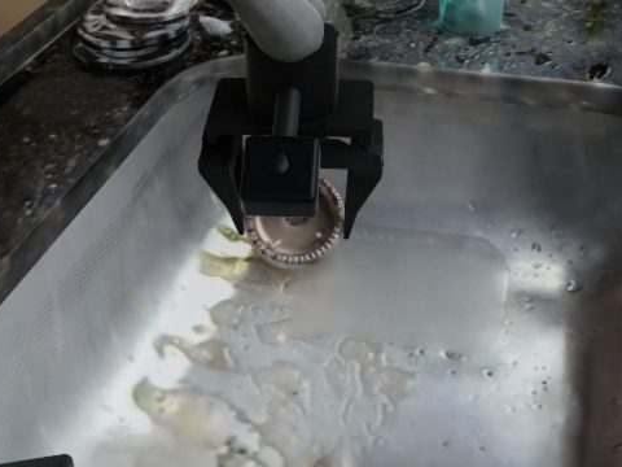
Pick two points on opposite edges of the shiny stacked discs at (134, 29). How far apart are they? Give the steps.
True size ~ 7.7 cm
Opposite edges: (76, 24), (179, 33)
Size in the image = sqrt((179 - 76)**2 + (33 - 24)**2) = 103 px
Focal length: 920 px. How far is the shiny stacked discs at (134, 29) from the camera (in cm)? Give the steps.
Depth = focal length * true size / size in the image = 920 * 7.7 / 103 = 68.8 cm
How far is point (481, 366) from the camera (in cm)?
57.0
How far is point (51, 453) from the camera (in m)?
0.50
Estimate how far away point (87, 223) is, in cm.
54.4
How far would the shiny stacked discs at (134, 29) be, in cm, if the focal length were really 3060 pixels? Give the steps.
Depth = focal length * true size / size in the image = 3060 * 7.7 / 103 = 228.8 cm
